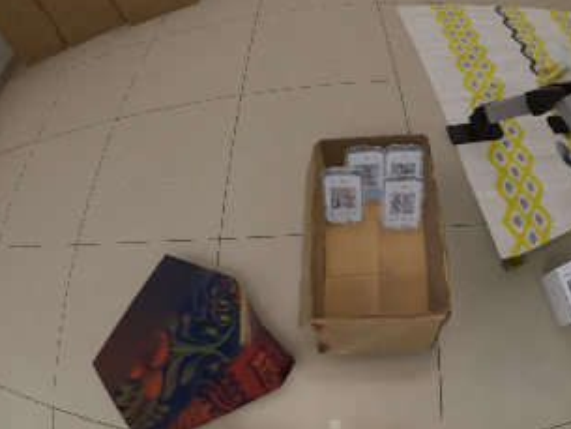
Tell me how far into the scene the brown carton near x=410, y=300 sits, measured from the camera. Give it in cm. Round it. Say it as you would aloud.
Eighty-three centimetres
If you measured from the camera, would pixel x=482, y=133 or pixel x=186, y=360 be closer?
Pixel x=186, y=360
What depth would a depth sensor at the camera report for pixel x=173, y=280? Give it in cm. Round it. Say it as you would aloud.
Ninety-five centimetres
What is the Euclidean distance between pixel x=175, y=291 and pixel x=186, y=360? Give it in cm. Round it. Say it as you would aloud.
Twenty centimetres
Tell me the distance between the brown carton near x=410, y=300 and pixel x=173, y=280. Give it in cm. Round it. Say it as you would aloud.
Sixty-five centimetres
So how far away from us is pixel x=175, y=291 in this picture? Give it in cm. Round it. Say it as you would aloud.
Ninety-three centimetres
